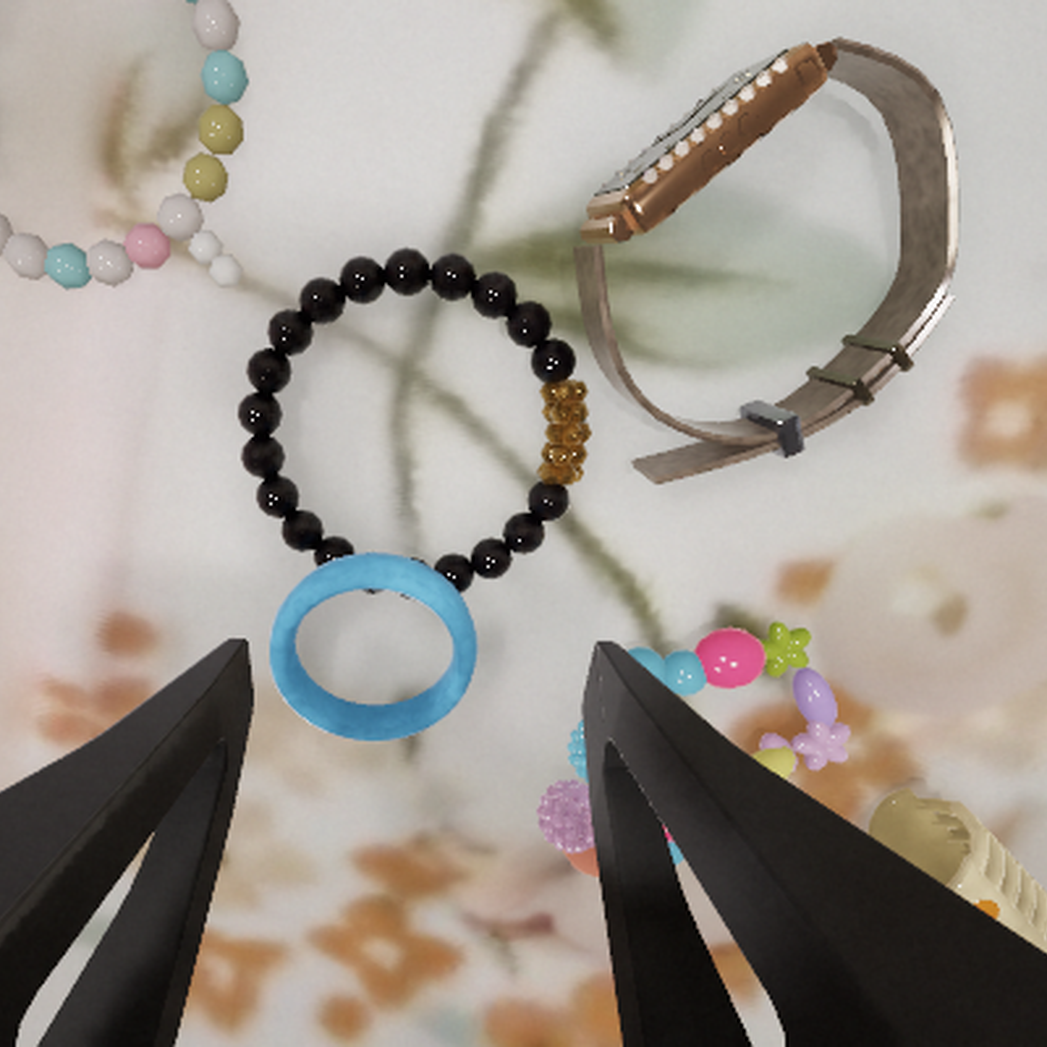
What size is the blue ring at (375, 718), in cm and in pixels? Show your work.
Physical span ≈ 3.8 cm
Edge pixels: (270, 646), (479, 646)
Span in pixels = 479 - 270 = 209 px
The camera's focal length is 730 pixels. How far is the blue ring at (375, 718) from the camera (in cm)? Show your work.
Distance = focal length · physical span / span in pixels = 730 · 3.8 / 209 = 13.3 cm
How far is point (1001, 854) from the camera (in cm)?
13.9
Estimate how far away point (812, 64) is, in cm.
10.0
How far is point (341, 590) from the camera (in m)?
0.12
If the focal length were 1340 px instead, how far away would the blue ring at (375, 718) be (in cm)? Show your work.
Distance = focal length · physical span / span in pixels = 1340 · 3.8 / 209 = 24.4 cm
